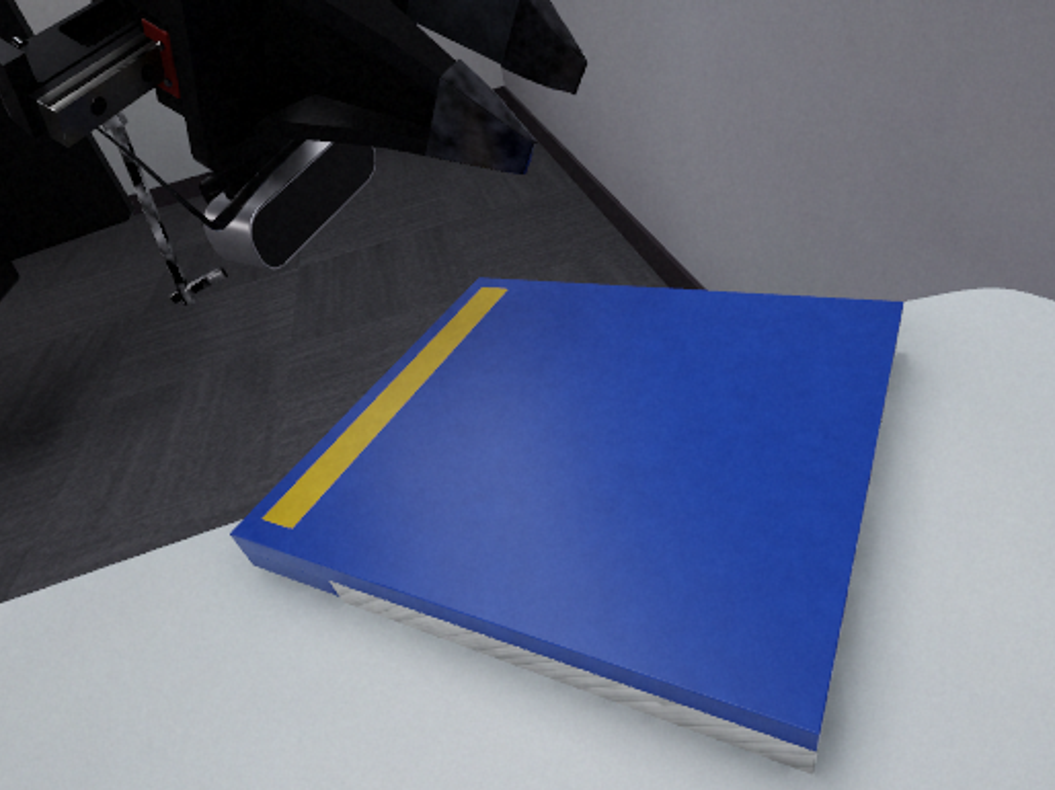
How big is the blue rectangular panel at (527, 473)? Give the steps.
Actual size ≈ 12.4 cm
Endpoints: (326, 435), (859, 538)
Size in the image = √((859 - 326)² + (538 - 435)²) = 543 px
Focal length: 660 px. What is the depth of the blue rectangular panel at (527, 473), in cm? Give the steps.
Depth = focal length · actual size / size in the image = 660 · 12.4 / 543 = 15.1 cm
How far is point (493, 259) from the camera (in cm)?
183.8
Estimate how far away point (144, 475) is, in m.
1.41
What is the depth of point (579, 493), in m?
0.14
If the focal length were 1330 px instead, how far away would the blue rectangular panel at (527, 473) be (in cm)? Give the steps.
Depth = focal length · actual size / size in the image = 1330 · 12.4 / 543 = 30.4 cm
